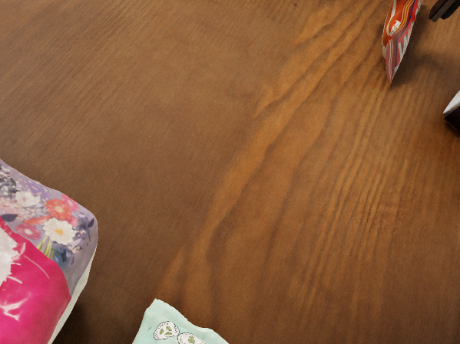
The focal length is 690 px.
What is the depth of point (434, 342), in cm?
45.8
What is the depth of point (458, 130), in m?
0.595
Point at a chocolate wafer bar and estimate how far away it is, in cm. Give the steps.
Position in the image: (396, 21)
Edge pixels: (382, 36), (407, 44)
Size in pixels = √((407 - 382)² + (44 - 36)²) = 26 px
Physical size ≈ 2.4 cm
Distance = focal length · physical size / size in pixels = 690 · 2.4 / 26 = 63.7 cm
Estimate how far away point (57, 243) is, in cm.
31.9
